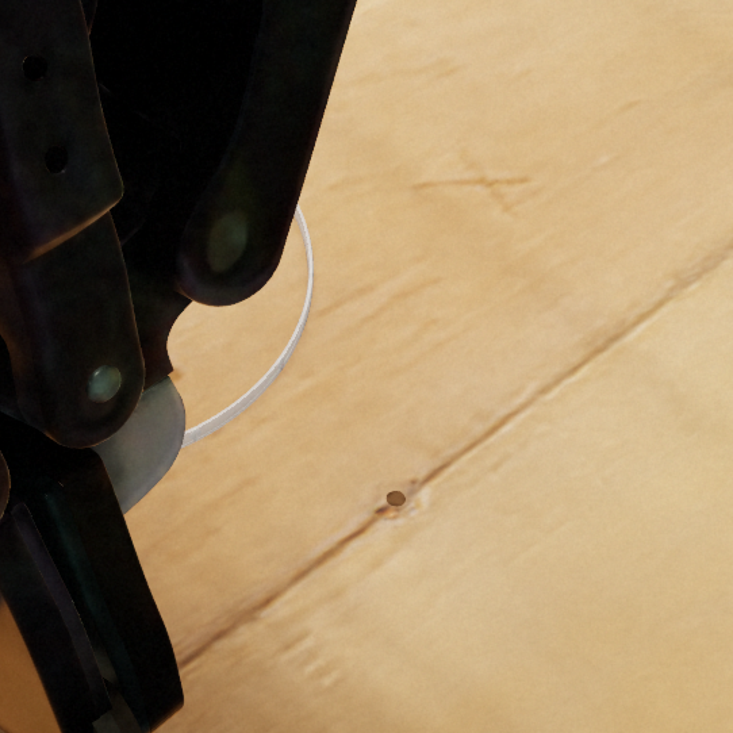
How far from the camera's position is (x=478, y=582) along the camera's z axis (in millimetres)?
503

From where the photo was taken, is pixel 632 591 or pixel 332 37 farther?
pixel 632 591

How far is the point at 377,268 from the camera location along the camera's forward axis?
1.776 feet

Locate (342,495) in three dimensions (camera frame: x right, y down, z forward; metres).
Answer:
(-0.003, 0.019, 0.512)

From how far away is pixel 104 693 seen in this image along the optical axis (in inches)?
13.98

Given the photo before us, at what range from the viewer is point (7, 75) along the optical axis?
308 millimetres

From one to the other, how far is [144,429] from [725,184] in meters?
0.224

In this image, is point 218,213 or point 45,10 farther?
point 218,213

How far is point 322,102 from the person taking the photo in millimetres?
341

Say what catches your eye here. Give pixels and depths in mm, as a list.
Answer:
- thin circular band [248,400]: 521 mm

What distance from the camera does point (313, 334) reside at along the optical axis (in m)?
0.532

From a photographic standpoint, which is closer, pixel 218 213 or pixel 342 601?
pixel 218 213

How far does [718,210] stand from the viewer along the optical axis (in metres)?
0.552

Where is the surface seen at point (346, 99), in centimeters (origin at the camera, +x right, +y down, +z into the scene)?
(-0.3, -4.3, 56.5)

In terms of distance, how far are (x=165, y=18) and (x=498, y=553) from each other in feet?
0.598

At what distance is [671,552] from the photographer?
1.667 feet

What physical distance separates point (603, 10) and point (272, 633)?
0.457 feet

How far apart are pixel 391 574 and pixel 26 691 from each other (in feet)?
0.505
